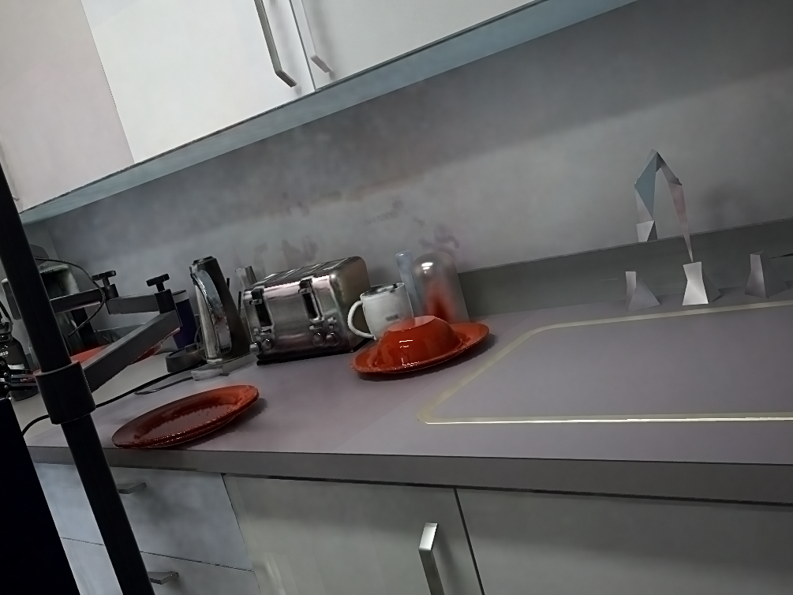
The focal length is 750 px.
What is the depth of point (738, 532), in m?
0.73
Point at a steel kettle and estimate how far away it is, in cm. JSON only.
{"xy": [216, 312], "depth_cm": 164.3}
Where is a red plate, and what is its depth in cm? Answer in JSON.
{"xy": [188, 421], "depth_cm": 131.5}
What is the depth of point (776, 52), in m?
1.14
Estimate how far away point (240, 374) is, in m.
1.66
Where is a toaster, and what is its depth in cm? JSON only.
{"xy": [304, 322], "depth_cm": 159.3}
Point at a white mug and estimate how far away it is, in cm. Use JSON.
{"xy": [391, 302], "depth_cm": 149.5}
